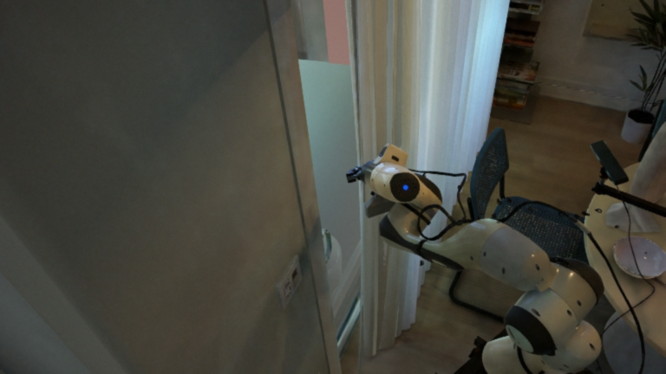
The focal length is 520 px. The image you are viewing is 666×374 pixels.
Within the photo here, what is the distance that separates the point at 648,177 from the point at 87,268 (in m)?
1.974

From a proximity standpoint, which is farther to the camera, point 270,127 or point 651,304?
point 651,304

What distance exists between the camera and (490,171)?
2.339 meters

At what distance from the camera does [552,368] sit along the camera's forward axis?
1.119 metres

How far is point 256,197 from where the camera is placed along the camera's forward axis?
3.851 feet

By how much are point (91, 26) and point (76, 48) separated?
0.036m

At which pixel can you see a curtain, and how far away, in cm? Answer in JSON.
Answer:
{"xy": [381, 78], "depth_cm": 141.2}

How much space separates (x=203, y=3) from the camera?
841mm

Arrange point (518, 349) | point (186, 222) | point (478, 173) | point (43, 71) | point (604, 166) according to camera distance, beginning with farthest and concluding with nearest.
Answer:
1. point (478, 173)
2. point (604, 166)
3. point (518, 349)
4. point (186, 222)
5. point (43, 71)

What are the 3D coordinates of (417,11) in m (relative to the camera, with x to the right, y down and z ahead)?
(0.219, -0.455, 1.358)

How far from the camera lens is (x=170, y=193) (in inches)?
34.97

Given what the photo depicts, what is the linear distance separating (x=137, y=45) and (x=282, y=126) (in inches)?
19.51

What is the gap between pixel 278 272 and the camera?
1397mm

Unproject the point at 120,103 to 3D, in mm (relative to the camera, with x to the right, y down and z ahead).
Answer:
(-297, -117, 735)

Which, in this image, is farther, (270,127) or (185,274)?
(270,127)

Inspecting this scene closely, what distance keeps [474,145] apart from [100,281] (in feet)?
9.073

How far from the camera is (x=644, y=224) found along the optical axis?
2.027 meters

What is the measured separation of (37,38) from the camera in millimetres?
595
